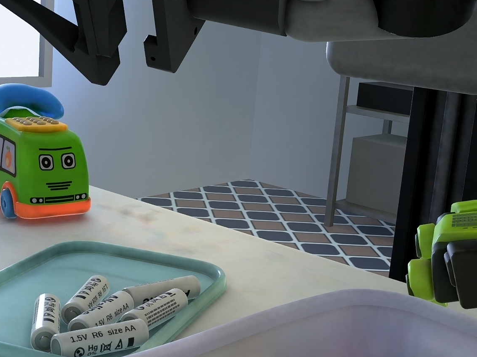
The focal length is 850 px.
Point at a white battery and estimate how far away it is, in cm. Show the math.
Position in the image: (138, 334)
Edge pixels: (50, 349), (148, 331)
Apparent size = sqrt((148 - 50)^2 + (349 - 331)^2) = 100 px
Real size: about 5.1 cm
Distance from the camera = focal length * real size / apparent size = 850 * 5.1 / 100 = 43.4 cm
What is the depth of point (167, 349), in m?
0.309
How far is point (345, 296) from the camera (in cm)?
37.7
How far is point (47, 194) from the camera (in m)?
0.646
